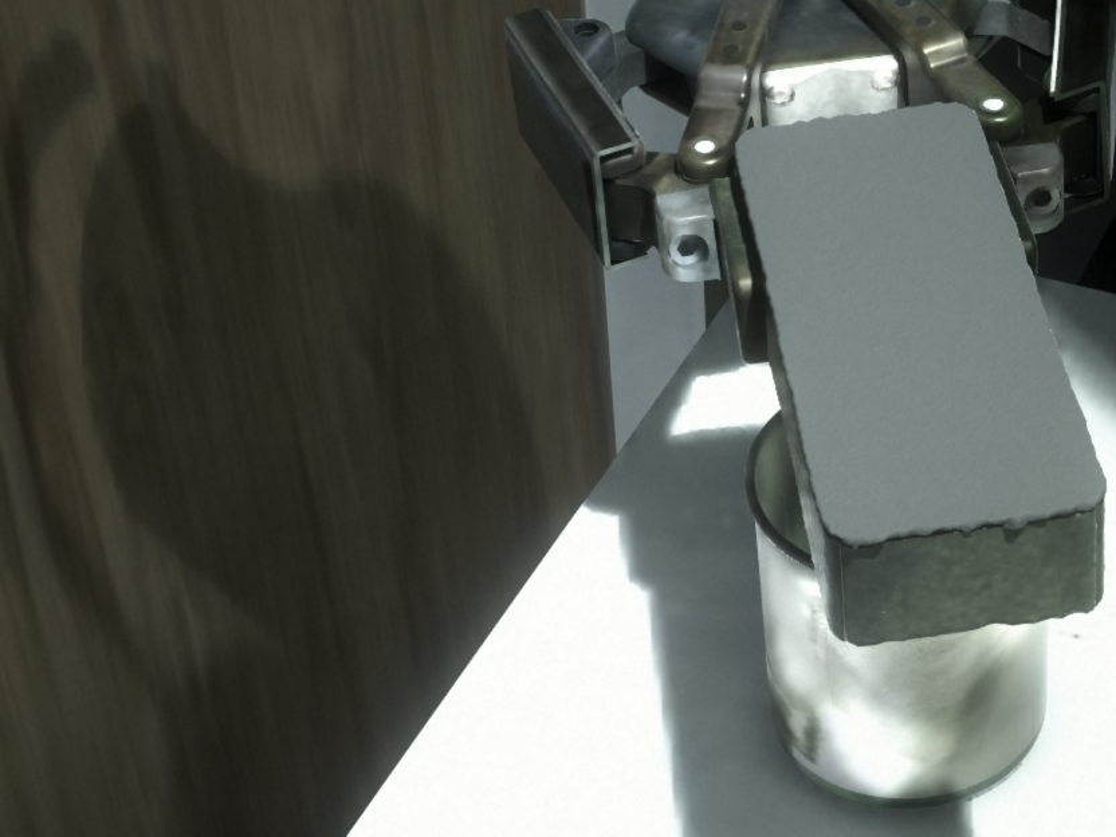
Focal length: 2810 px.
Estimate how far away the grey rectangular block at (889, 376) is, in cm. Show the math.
True size ≈ 5.4 cm
Endpoints: (778, 401), (1055, 340)
Size in pixels = √((1055 - 778)² + (401 - 340)²) = 284 px
Depth = focal length · true size / size in pixels = 2810 · 5.4 / 284 = 53.4 cm
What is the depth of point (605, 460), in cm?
174.9
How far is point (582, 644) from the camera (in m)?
0.632
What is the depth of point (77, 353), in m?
1.182
